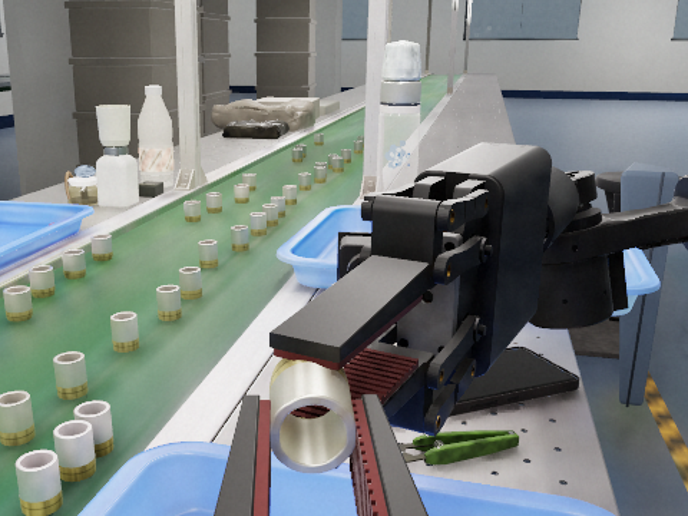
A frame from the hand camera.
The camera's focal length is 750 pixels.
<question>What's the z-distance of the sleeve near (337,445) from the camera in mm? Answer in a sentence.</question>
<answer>Relative to the camera, the sleeve near (337,445) sits at a depth of 201 millimeters.</answer>
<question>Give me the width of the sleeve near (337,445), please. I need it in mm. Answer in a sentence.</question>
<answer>Edge to edge, the sleeve near (337,445) spans 21 millimeters.</answer>
